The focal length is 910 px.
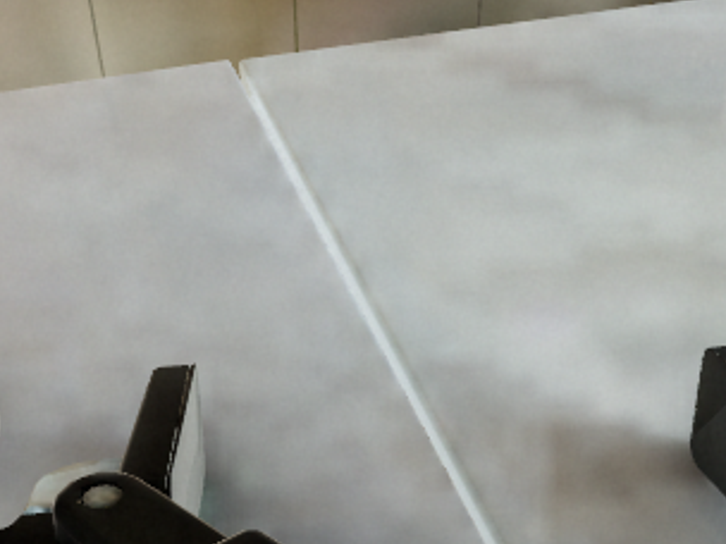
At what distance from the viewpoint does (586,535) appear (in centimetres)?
14.6

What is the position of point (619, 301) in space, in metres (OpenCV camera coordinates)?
(0.054, 0.007, 0.199)

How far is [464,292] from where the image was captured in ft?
0.663

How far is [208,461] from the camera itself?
0.507ft

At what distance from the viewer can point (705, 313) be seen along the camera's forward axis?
0.642 ft

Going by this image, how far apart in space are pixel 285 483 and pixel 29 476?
4.5 cm

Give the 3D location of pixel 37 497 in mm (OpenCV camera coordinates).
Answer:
(-42, 29, 112)

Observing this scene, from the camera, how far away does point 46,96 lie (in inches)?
11.43

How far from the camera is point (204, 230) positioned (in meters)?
0.220

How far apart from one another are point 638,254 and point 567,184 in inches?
1.37

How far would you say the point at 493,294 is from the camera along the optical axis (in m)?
0.201

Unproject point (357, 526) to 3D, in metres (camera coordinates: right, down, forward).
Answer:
(-0.001, 0.041, 0.143)

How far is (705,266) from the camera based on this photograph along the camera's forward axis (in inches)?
8.29

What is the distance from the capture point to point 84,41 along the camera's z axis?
0.870m
